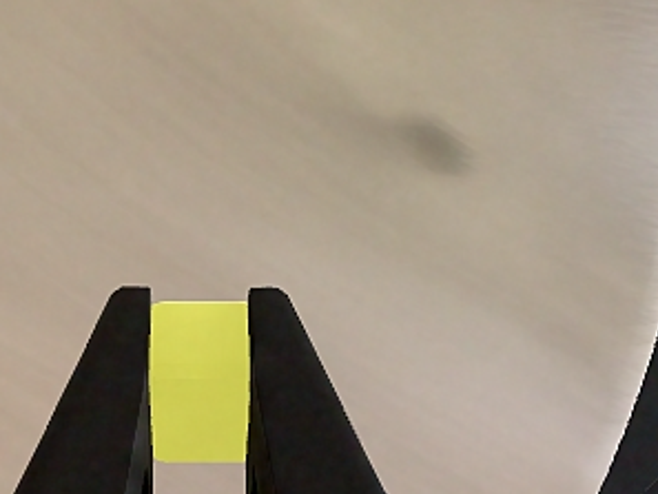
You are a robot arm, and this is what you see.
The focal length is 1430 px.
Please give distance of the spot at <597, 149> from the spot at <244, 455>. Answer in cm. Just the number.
10.7

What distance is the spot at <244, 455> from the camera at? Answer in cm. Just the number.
13.2

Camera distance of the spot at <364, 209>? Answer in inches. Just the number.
10.0

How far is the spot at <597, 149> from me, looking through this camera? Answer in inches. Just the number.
8.7

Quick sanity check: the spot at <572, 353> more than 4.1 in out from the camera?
Yep

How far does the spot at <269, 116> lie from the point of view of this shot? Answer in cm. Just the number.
26.5

